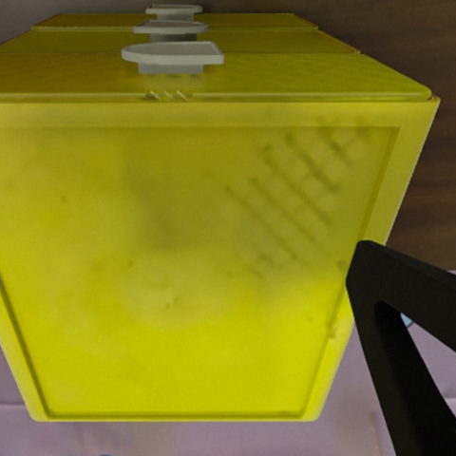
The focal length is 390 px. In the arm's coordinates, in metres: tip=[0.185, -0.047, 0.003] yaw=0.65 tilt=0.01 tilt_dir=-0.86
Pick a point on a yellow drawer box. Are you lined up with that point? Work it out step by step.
Yellow drawer box: at (140, 170)
Spot straight below the gripper: (175, 159)
Offset right in the image ≈ -0.014 m
Offset up in the image ≈ -0.005 m
Image right, in the arm's axes = (cos(yaw), sin(yaw)) = (cos(0.65), sin(0.65)) = (0.796, 0.605)
Image up, in the arm's axes = (-sin(yaw), cos(yaw)) = (-0.605, 0.796)
Move = offset right * image right + offset up * image up = -0.014 * (0.796, 0.605) + (-0.005) * (-0.605, 0.796) = (-0.008, -0.012) m
Target = tip + move = (0.185, -0.047) + (-0.008, -0.012) = (0.177, -0.059) m
Length of the move = sqrt((-0.008)^2 + (-0.012)^2) = 0.014 m
Lined up (within 0.02 m)? 0.014 < 0.02, so yes
